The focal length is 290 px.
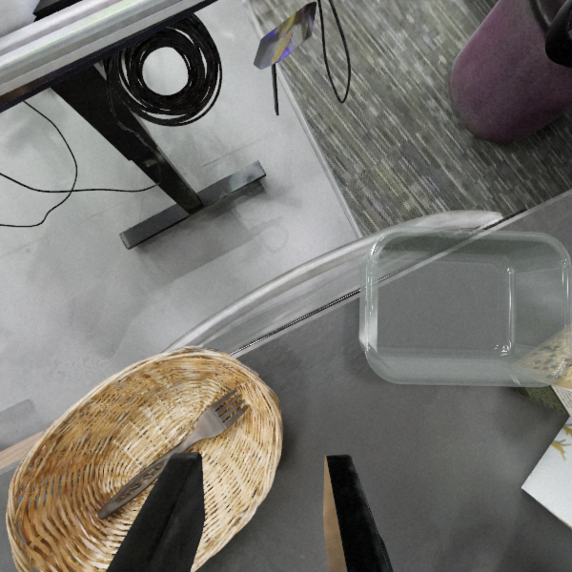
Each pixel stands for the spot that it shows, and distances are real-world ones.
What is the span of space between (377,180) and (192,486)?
4.201 feet

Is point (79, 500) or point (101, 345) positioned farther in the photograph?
point (101, 345)

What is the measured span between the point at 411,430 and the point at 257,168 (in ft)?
3.396

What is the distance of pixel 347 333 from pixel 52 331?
1.265 meters

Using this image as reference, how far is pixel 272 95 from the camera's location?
118.3cm

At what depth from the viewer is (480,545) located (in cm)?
29.2

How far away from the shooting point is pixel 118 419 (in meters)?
0.273

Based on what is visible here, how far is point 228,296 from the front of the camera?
115.1cm

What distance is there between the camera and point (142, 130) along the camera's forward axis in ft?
1.953

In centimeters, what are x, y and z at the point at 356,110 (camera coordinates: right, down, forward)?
(29.2, -72.6, 119.2)

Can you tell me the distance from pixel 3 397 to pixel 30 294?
39.4 centimetres

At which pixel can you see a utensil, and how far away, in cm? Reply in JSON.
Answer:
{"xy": [143, 480], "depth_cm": 26.5}

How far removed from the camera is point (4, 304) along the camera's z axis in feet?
3.690

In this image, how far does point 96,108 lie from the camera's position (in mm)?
500

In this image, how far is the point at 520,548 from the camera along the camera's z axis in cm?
29.3

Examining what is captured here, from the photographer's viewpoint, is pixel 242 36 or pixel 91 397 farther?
pixel 242 36

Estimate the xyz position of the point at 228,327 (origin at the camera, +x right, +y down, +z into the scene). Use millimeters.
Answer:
(-223, 162, 1147)

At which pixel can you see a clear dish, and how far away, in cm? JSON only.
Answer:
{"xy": [410, 303], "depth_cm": 29.1}
